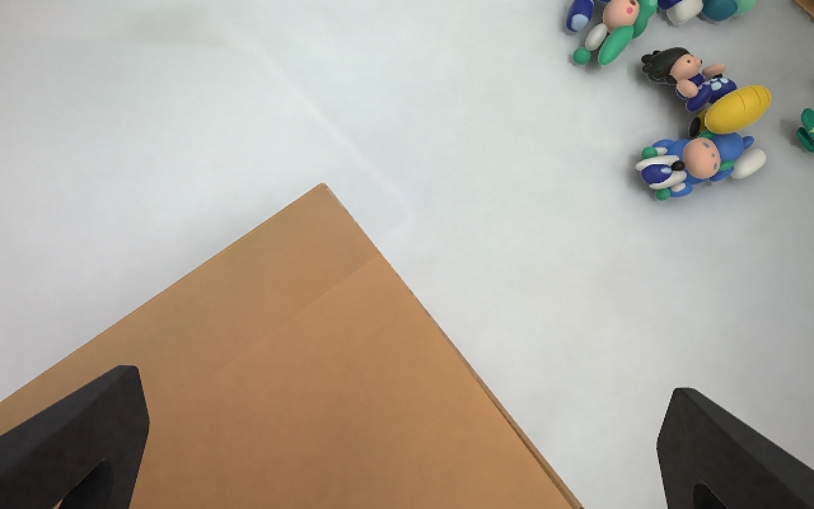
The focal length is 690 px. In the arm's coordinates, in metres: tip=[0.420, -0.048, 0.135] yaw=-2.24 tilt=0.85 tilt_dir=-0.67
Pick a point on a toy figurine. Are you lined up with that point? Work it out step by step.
Toy figurine: at (729, 103)
Going straight down, the gripper lands at: (401, 428)
Offset right in the picture ≈ 0.183 m
Offset up in the picture ≈ 0.193 m
Picture right, in the arm's axes = (cos(yaw), sin(yaw)) = (cos(-2.24), sin(-2.24)) = (-0.620, -0.784)
Picture up, in the arm's axes = (-sin(yaw), cos(yaw)) = (0.784, -0.620)
Move = offset right × picture right + offset up × picture up = 0.183 × (-0.620, -0.784) + 0.193 × (0.784, -0.620) = (0.038, -0.263) m
Target = tip + move = (0.420, -0.048) + (0.038, -0.263) = (0.458, -0.311) m
Length of the move = √(0.038² + (-0.263)²) = 0.266 m
Lined up (within 0.02 m)? 0.266 ≥ 0.02, so no
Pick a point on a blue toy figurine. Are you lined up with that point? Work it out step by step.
Blue toy figurine: at (662, 160)
Going straight down, the gripper lands at: (401, 428)
Offset right in the picture ≈ 0.151 m
Offset up in the picture ≈ 0.167 m
Picture right, in the arm's axes = (cos(yaw), sin(yaw)) = (cos(-2.24), sin(-2.24)) = (-0.620, -0.784)
Picture up, in the arm's axes = (-sin(yaw), cos(yaw)) = (0.784, -0.620)
Move = offset right × picture right + offset up × picture up = 0.151 × (-0.620, -0.784) + 0.167 × (0.784, -0.620) = (0.037, -0.222) m
Target = tip + move = (0.420, -0.048) + (0.037, -0.222) = (0.457, -0.270) m
Length of the move = √(0.037² + (-0.222)²) = 0.225 m
Lined up (within 0.02 m)? 0.225 ≥ 0.02, so no
